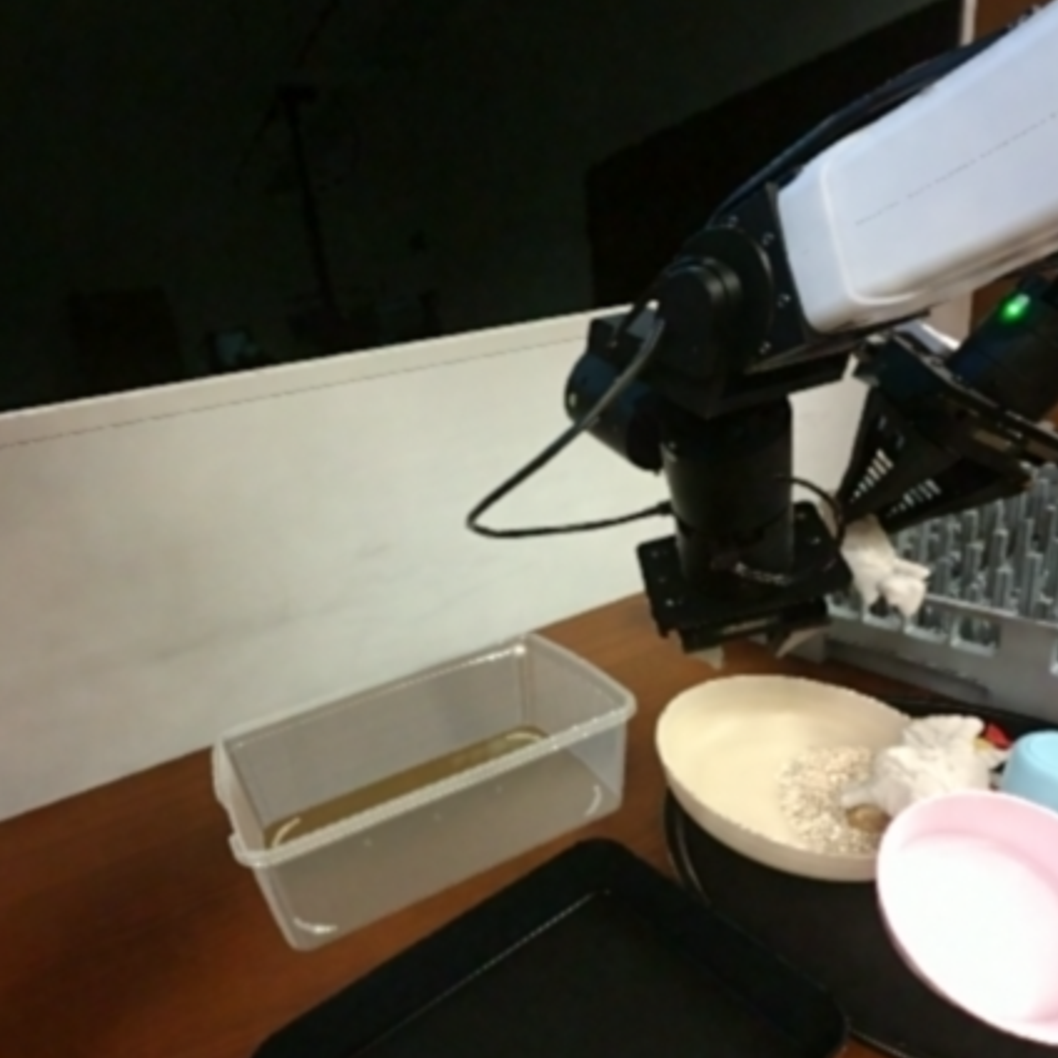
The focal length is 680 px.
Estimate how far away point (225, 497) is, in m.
0.711
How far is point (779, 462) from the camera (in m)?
0.301
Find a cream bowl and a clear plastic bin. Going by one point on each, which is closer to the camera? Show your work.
Cream bowl: at (727, 787), depth ≈ 53.7 cm
Clear plastic bin: at (522, 737), depth ≈ 67.5 cm
Depths: 53.7 < 67.5
Closer: cream bowl
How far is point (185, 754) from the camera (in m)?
0.759
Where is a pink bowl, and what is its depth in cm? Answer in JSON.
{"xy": [1049, 939], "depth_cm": 37.3}
